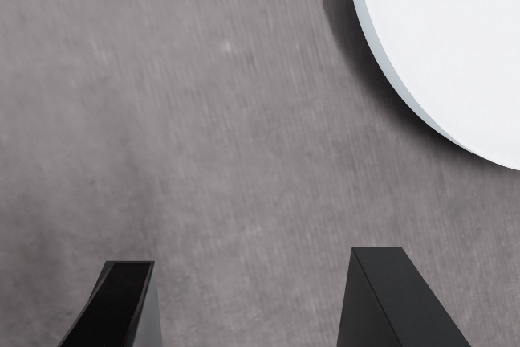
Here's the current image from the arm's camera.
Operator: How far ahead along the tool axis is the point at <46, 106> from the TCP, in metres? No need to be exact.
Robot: 0.08 metres
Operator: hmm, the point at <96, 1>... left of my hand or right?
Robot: left
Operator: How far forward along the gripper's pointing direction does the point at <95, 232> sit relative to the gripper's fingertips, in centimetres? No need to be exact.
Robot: 6 centimetres
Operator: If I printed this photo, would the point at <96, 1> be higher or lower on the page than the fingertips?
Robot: higher
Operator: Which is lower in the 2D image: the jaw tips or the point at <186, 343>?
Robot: the point at <186, 343>
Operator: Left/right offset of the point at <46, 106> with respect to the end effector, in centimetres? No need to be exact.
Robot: 7 centimetres left
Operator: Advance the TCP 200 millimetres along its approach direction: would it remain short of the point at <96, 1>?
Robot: nope
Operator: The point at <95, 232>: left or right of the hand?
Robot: left
